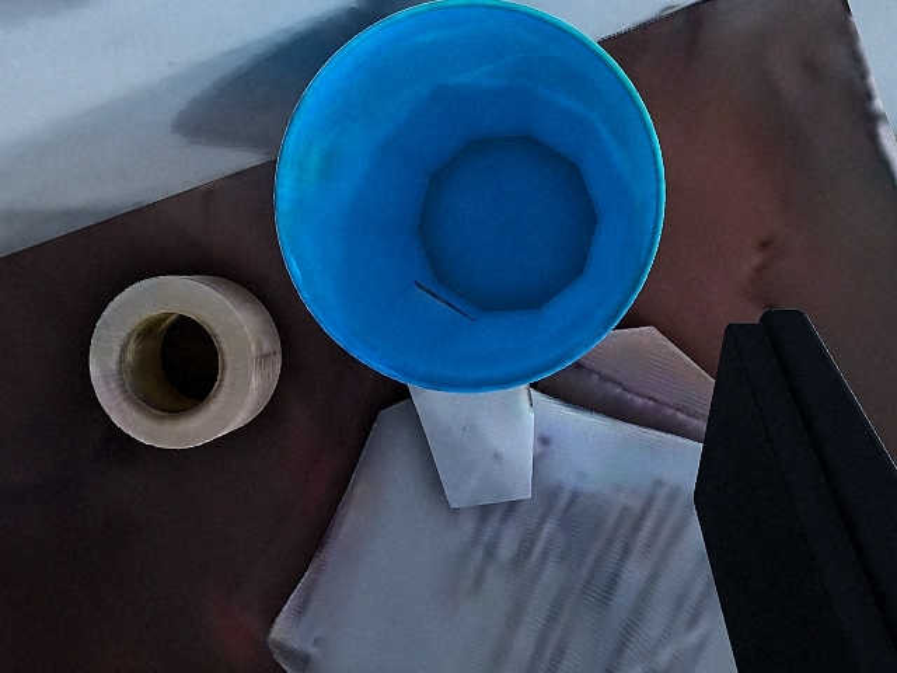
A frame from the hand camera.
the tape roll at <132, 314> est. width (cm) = 5.1
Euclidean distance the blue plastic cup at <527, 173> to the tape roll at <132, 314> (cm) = 11.3
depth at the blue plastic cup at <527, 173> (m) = 0.289
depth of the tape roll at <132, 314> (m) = 0.284
